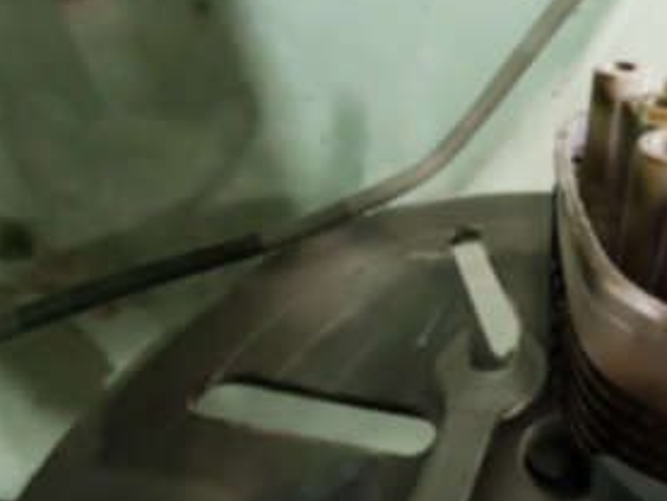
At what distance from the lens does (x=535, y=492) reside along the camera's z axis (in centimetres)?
12.9

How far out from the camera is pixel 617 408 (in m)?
0.106

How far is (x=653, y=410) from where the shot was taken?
0.096 meters

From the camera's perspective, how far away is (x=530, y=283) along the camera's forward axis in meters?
0.186

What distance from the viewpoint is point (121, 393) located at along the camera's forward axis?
0.190 meters

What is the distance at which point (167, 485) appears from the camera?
0.161 meters

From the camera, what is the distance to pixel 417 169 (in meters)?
0.209

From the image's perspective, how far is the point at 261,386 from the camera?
0.184m

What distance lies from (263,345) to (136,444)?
0.041 m

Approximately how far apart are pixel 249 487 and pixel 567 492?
8.6 cm

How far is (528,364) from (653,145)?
0.084m

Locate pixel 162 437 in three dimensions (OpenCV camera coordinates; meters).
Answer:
(-0.040, 0.050, 0.173)

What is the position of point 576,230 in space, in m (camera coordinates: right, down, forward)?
(0.057, -0.004, 0.105)

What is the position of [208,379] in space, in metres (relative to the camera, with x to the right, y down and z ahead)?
(-0.032, 0.038, 0.187)

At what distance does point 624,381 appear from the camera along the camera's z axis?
0.327 feet
